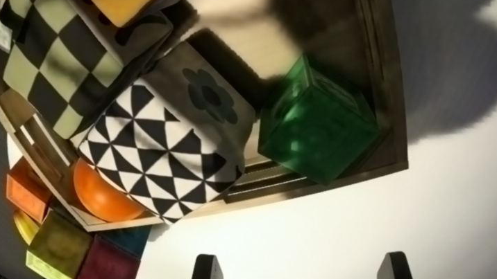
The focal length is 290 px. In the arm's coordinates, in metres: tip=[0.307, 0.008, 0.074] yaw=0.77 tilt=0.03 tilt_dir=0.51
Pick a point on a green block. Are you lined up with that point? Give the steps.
Green block: pixel (316, 129)
Spot straight below the gripper: (292, 145)
Gap right in the image ~ 0.013 m
Gap up in the image ~ 0.012 m
Image right, in the arm's axes = (cos(yaw), sin(yaw)) = (cos(0.77), sin(0.77)) = (0.718, 0.696)
Image up, in the arm's axes = (-sin(yaw), cos(yaw)) = (-0.696, 0.718)
Move = gap right * image right + gap up * image up = 0.013 * (0.718, 0.696) + 0.012 * (-0.696, 0.718) = (0.001, 0.018) m
Target = tip + move = (0.307, 0.008) + (0.001, 0.018) = (0.308, 0.026) m
Length of the move = sqrt(0.001**2 + 0.018**2) = 0.018 m
Lined up (within 0.02 m)? 0.018 < 0.02, so yes
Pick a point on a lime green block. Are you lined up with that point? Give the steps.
Lime green block: pixel (51, 255)
Spot straight below the gripper: (292, 145)
Gap right in the image ~ -0.225 m
Gap up in the image ~ -0.102 m
Image right, in the arm's axes = (cos(yaw), sin(yaw)) = (cos(0.77), sin(0.77)) = (0.718, 0.696)
Image up, in the arm's axes = (-sin(yaw), cos(yaw)) = (-0.696, 0.718)
Move = gap right * image right + gap up * image up = -0.225 * (0.718, 0.696) + (-0.102) * (-0.696, 0.718) = (-0.091, -0.230) m
Target = tip + move = (0.307, 0.008) + (-0.091, -0.230) = (0.216, -0.222) m
Length of the move = sqrt((-0.091)**2 + (-0.230)**2) = 0.247 m
Lined up (within 0.02 m)? 0.247 >= 0.02, so no
